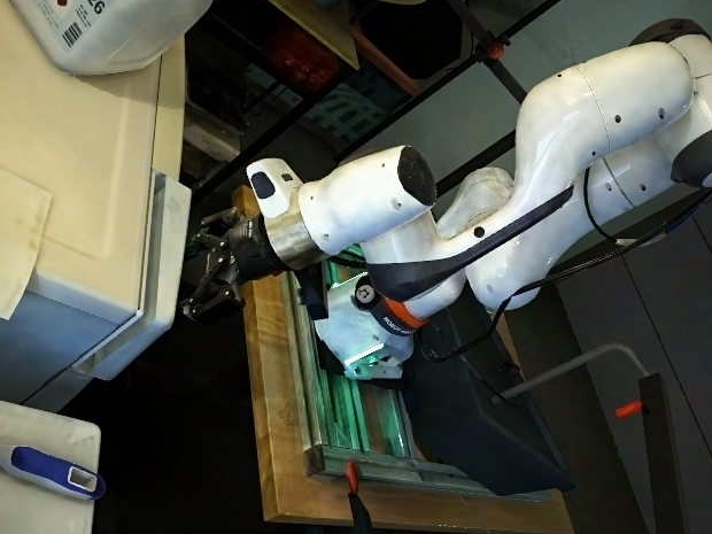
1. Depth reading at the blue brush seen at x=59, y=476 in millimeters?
657 millimetres
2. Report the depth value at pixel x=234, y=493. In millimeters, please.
2051 millimetres
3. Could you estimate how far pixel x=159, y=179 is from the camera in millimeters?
896 millimetres
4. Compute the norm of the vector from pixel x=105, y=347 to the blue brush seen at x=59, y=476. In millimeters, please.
209 millimetres
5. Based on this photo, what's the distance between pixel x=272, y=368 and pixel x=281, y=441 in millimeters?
123 millimetres
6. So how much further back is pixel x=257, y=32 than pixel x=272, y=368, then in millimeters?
608 millimetres
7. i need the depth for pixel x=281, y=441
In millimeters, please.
1070 millimetres
